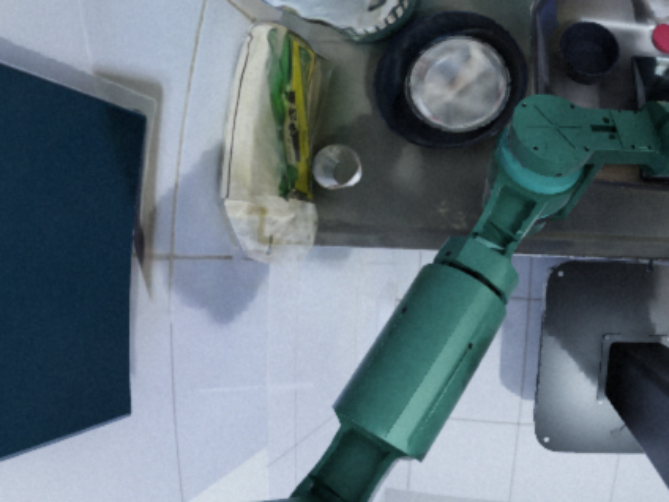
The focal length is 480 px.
| width (the round bowl at 450,65) (millimeters) | 126 |
| the round bowl at 450,65 distance to camera (millimeters) | 631 |
| d(the round bowl at 450,65, the clear cup at 341,160) (millimeters) | 204 |
